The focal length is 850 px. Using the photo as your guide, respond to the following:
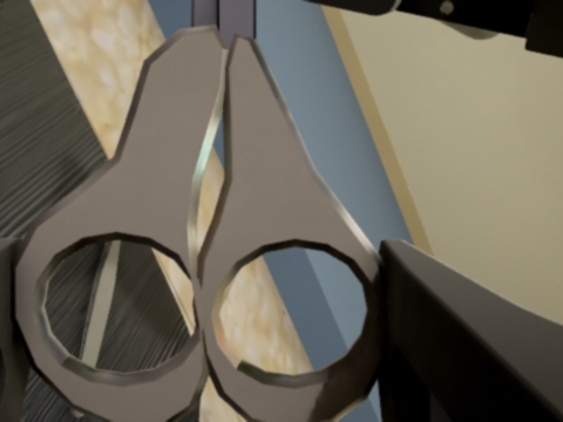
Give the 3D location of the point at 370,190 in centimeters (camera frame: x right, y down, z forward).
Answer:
(20.4, -4.7, 195.9)

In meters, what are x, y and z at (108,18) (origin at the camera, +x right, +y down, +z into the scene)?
(-0.224, -0.250, 1.092)

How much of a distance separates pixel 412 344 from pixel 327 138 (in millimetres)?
1646

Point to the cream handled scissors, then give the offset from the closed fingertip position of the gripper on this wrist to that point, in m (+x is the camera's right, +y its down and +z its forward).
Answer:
(149, 191), offset (-0.005, -0.011, -0.011)

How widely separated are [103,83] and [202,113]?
95.8 cm

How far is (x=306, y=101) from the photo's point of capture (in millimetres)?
1654

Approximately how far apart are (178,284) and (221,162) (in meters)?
0.314

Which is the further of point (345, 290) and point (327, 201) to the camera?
point (345, 290)

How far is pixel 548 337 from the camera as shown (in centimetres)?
6.6

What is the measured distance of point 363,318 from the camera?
1.550 m

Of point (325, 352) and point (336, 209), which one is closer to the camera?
point (336, 209)

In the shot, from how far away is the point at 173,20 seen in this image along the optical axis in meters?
1.241

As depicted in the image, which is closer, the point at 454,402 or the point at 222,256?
the point at 454,402

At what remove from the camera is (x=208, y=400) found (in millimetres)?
1028

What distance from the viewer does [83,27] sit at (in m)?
1.019

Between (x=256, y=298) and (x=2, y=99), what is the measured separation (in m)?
0.944

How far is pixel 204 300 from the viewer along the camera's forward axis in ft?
0.328

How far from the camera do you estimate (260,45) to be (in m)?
1.469
